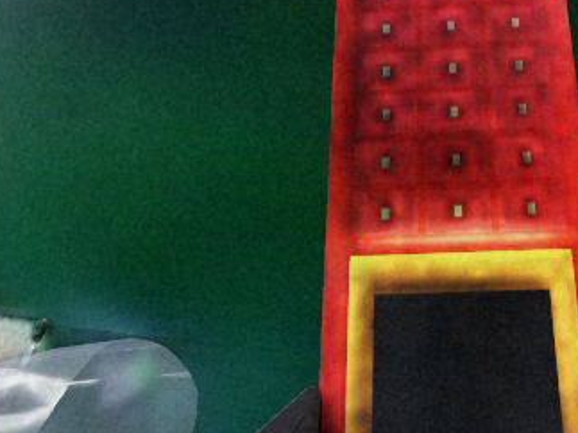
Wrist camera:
camera to the spot at pixel x=310, y=392 distance pls
Report lengths in inches. Tell me briefly.
=> 4.3 in, roughly.
What's the distance from my viewpoint to the spot at pixel x=432, y=314, in inches? Tell me briefly.
=> Roughly 4.2 in.
What's the spatial distance between the spot at pixel x=432, y=314 and the spot at pixel x=482, y=423, in inches? Tell me briefly.
=> Around 0.8 in.
Between the spot at pixel x=473, y=40 and the spot at pixel x=500, y=369, how far is it, in inches? Tell me briefly.
=> It comes to 2.6 in.
Tell me how far into the scene the spot at pixel x=460, y=133 sits, measured from the camera. Report lengths in inches. Tell me briefly.
=> The camera is 4.5 in from the spot at pixel x=460, y=133.
Along the viewing direction, how far away is the spot at pixel x=473, y=40, in inches? Tell me briefly.
=> The depth is 4.7 in.
